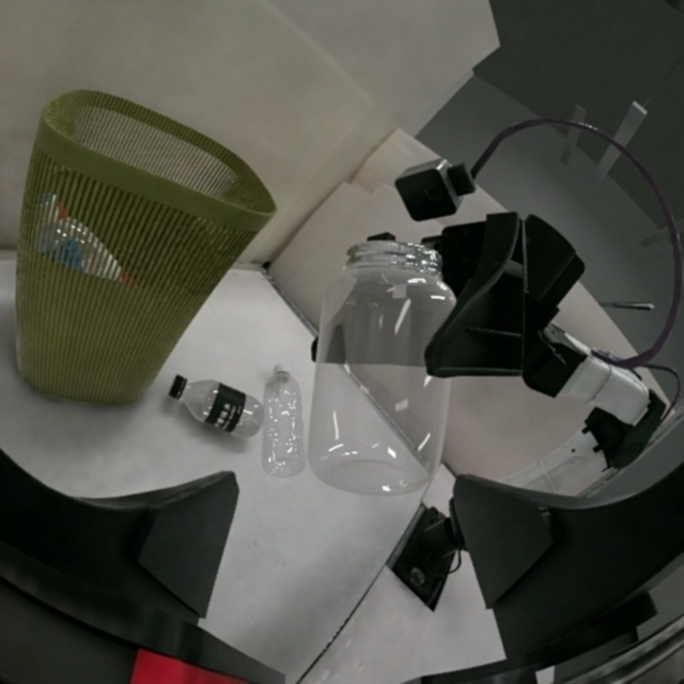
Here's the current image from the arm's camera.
Q: Is the tool tip left of the olive green bin at [104, 357]? (yes/no)
A: No
Q: Is the tool tip left of pixel [575, 353]? (yes/no)
A: Yes
Q: Is the tool tip left of the plastic bottle at [212, 407]? (yes/no)
A: No
Q: Is the tool tip left of the clear plastic bottle at [283, 437]? (yes/no)
A: No
Q: Is the tool tip left of pixel [153, 375]? (yes/no)
A: No
Q: lateral/vertical alignment correction for pixel [337, 555]
A: 0.9cm to the left and 37.0cm down
